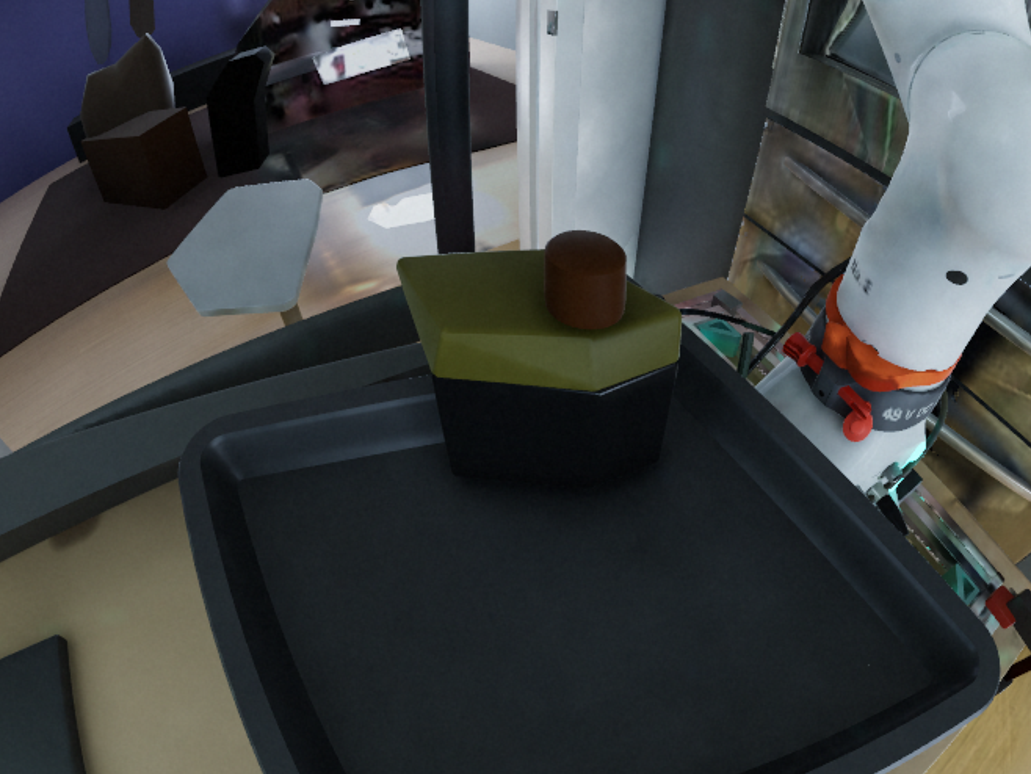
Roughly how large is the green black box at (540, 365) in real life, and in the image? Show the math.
Actual size ≈ 12.4 cm
Endpoints: (432, 383), (679, 343)
Size in pixels = √((679 - 432)² + (383 - 343)²) = 250 px
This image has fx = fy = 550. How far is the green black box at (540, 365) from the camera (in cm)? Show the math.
Distance = focal length · actual size / size in pixels = 550 · 12.4 / 250 = 27.3 cm
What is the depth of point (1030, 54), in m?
0.16
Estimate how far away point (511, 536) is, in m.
0.31
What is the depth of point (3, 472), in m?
0.37
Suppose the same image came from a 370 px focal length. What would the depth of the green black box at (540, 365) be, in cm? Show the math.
Distance = focal length · actual size / size in pixels = 370 · 12.4 / 250 = 18.4 cm
